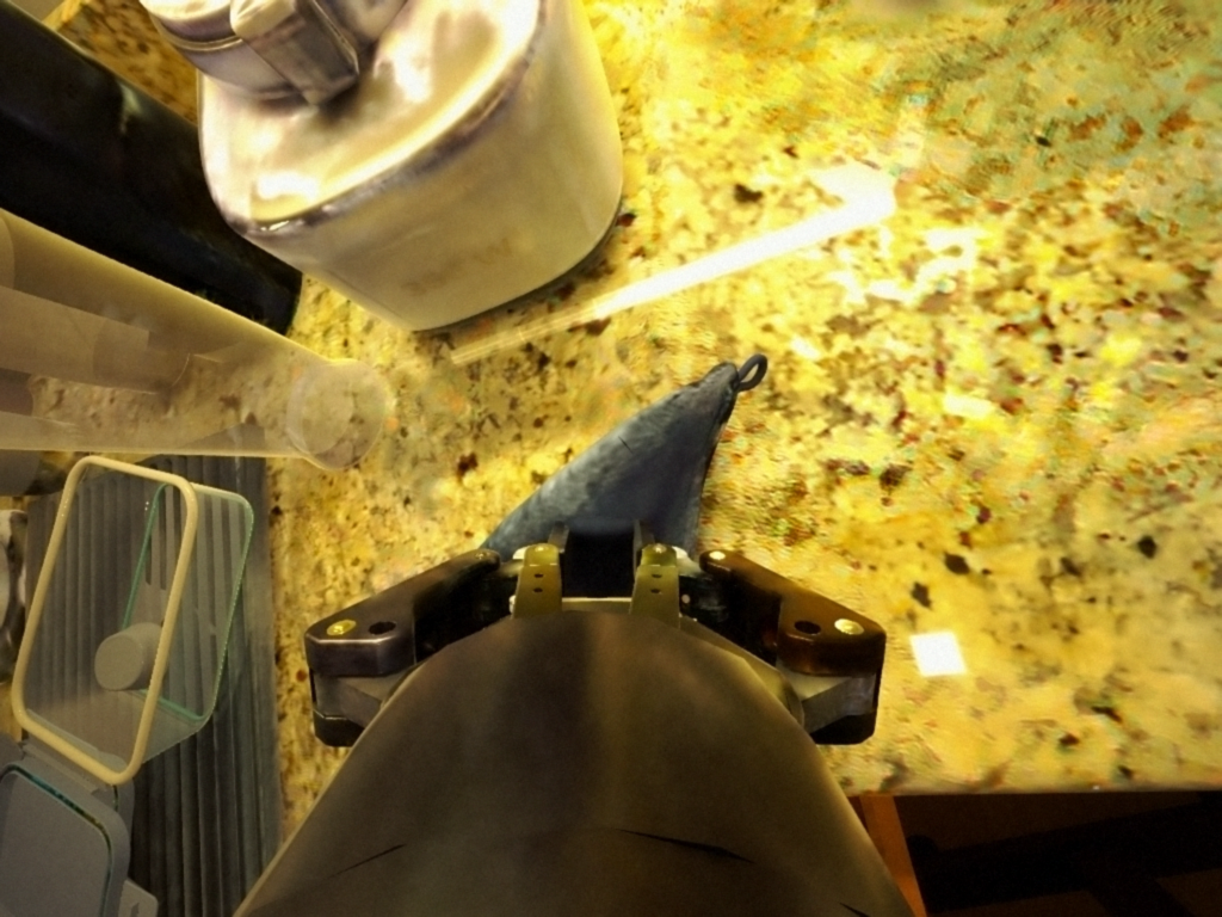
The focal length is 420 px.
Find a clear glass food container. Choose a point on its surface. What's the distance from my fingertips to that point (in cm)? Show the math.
Where the fingertips would meet: pixel (602, 540), depth ≈ 19.2 cm
Clear glass food container: pixel (75, 617), depth ≈ 33.7 cm
Forward = object depth − fingertip depth = 33.7 − 19.2 = 14.5 cm
Right of the fingertips ≈ -42.5 cm
Down from the fingertips ≈ 9.1 cm
Straight-line distance = √(forward² + right² + down²) = √(14.5² + (-42.5)² + 9.1²) = 45.8 cm
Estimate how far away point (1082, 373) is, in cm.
19.7
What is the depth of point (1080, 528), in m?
0.191
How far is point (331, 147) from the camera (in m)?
0.185
